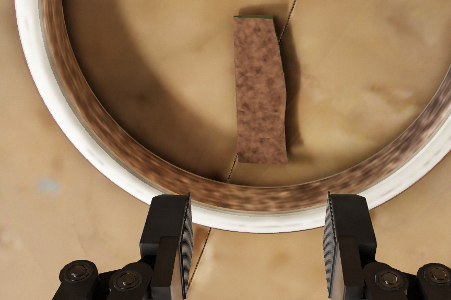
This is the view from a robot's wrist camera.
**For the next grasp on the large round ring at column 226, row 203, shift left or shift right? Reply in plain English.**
Compared with the jaws, the large round ring is off to the left.

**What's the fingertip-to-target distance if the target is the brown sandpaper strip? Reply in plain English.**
The brown sandpaper strip is located 9.0 centimeters from the end effector's fingertips.

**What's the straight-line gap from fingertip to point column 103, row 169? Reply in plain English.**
Measured at the fingertips, my distance to point column 103, row 169 is 9.4 centimeters.

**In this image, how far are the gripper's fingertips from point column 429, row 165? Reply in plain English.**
Point column 429, row 165 lies roughly 9.6 centimeters from the fingertips.

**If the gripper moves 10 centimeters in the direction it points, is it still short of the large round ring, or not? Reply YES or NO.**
NO

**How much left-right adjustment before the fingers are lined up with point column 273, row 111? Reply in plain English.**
The arm's lateral step to align the jaws with point column 273, row 111 is 0.4 centimeters to the right.

